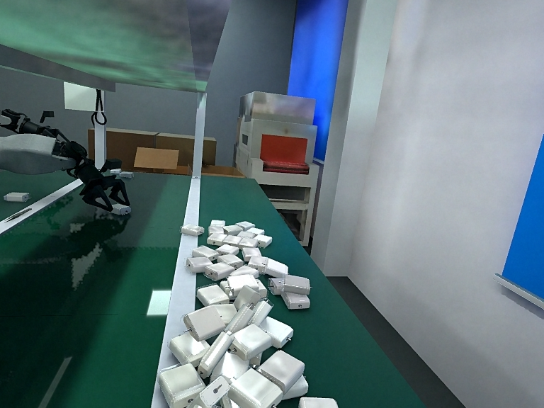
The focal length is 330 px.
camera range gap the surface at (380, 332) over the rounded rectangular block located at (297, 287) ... 120 centimetres.
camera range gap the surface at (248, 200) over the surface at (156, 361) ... 89 centimetres.
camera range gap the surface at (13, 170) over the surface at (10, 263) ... 30 centimetres.
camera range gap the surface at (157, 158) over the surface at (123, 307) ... 208 centimetres.
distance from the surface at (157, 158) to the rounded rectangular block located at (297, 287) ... 229 centimetres.
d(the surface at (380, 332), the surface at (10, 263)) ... 171 centimetres.
